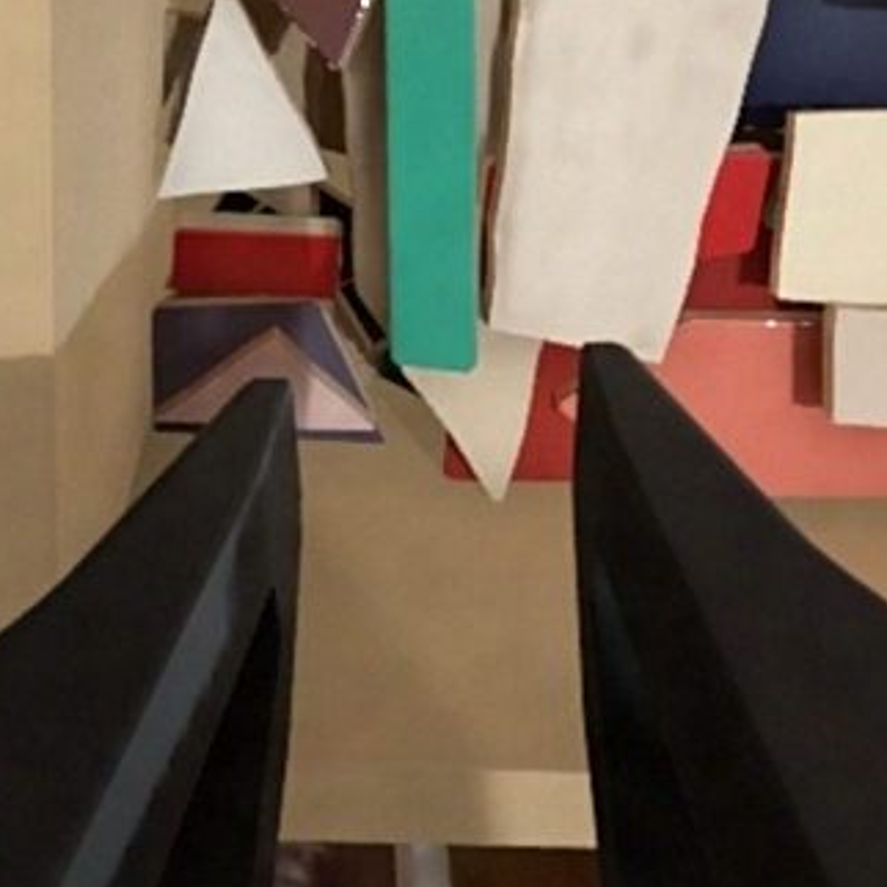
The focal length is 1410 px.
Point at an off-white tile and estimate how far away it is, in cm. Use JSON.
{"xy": [662, 45], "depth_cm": 14.9}
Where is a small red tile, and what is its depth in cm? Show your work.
Pixel: (260, 252)
Edges: (173, 250), (341, 259)
Size in the image = √((341 − 173)² + (259 − 250)²) = 168 px
True size ≈ 2.0 cm
Distance from the camera = focal length × true size ÷ size in the image = 1410 × 2.0 ÷ 168 = 16.8 cm
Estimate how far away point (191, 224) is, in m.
0.164
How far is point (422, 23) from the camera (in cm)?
13.6
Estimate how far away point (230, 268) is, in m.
0.170
